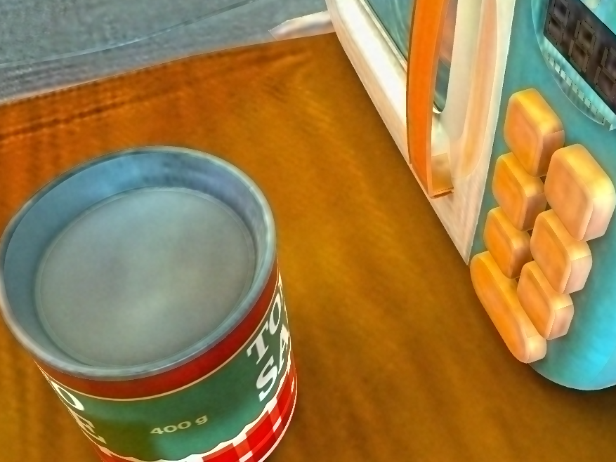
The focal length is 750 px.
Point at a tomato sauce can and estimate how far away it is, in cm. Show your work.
Position in the image: (189, 326)
Opposite edges: (11, 331), (282, 292)
Span in the image = √((282 - 11)² + (331 - 292)²) = 274 px
True span ≈ 6.3 cm
Depth = focal length · true span / span in the image = 750 · 6.3 / 274 = 17.2 cm
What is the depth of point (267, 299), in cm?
18.1
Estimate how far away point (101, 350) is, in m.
0.174
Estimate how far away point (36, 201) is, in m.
0.191
